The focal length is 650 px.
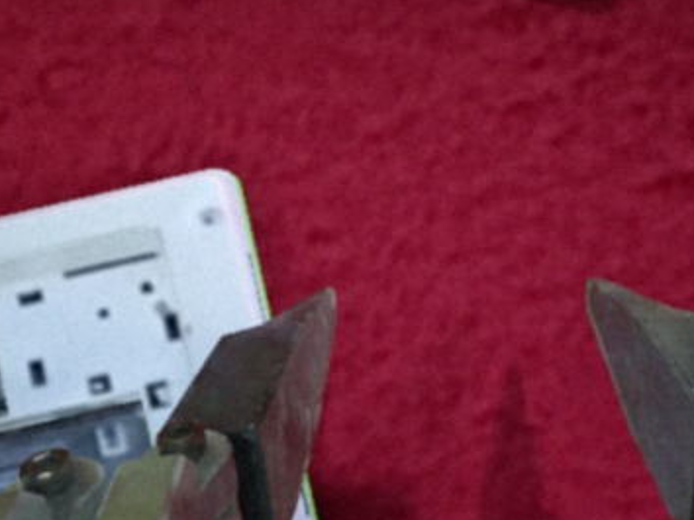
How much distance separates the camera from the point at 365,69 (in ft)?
0.62

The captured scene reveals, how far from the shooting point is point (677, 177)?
0.18 m

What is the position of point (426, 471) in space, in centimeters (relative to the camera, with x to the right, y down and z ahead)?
(2.4, 6.2, 18.7)

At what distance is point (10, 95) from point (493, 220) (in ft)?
0.48

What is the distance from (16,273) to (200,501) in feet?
0.45

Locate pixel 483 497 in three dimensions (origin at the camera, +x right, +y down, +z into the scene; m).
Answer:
(0.040, 0.069, 0.185)

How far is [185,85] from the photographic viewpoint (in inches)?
7.75

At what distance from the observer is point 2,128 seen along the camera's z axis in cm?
20.4

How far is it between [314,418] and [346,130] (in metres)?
0.10

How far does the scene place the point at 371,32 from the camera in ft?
0.62

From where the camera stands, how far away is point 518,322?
184 mm

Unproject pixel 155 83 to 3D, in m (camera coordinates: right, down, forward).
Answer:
(-0.055, -0.052, 0.198)

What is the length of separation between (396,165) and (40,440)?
0.13m

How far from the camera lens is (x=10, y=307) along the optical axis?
0.599 feet

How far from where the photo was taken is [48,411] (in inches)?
7.13

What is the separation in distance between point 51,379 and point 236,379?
11.0 cm

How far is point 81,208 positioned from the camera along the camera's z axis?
0.18m

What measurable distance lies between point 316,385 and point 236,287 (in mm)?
69
